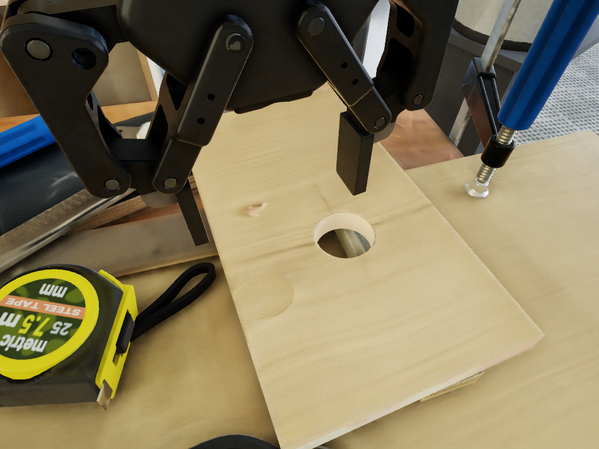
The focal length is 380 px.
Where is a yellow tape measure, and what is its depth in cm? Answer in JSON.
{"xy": [45, 306], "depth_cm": 18.5}
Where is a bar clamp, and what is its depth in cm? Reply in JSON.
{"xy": [495, 134], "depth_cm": 28.5}
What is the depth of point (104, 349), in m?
0.185
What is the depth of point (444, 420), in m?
0.205
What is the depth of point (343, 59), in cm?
12.8
